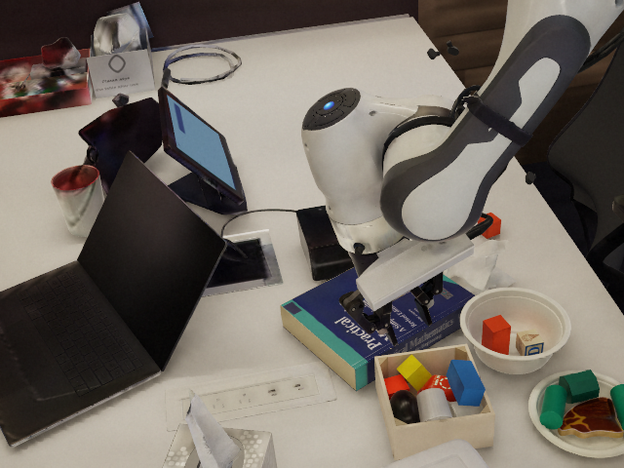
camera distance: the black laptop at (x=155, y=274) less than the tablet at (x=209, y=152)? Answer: Yes.
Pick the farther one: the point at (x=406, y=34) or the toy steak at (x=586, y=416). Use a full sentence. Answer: Of the point at (x=406, y=34) and the toy steak at (x=586, y=416), the one sitting further away is the point at (x=406, y=34).
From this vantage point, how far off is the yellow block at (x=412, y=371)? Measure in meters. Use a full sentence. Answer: From the viewpoint of this photo, the yellow block at (x=412, y=371) is 1.12m away.
